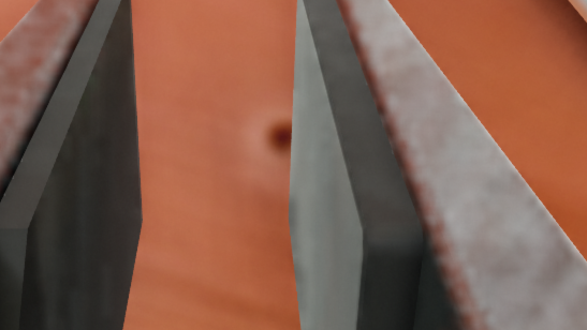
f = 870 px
1. From where this photo was taken, how far away is point [489, 174]? Reply in plain English.
4.8 centimetres, roughly.
2. From the camera's viewpoint, is point [439, 325] closer in than point [422, 72]? Return a boolean.
True
3. Could you estimate how far point [173, 134] is from the camera? Reply in plain English.
Looks like 13.7 centimetres.
4. please estimate depth for point [434, 49]
Reply in plain English.
It's about 13.4 centimetres away.
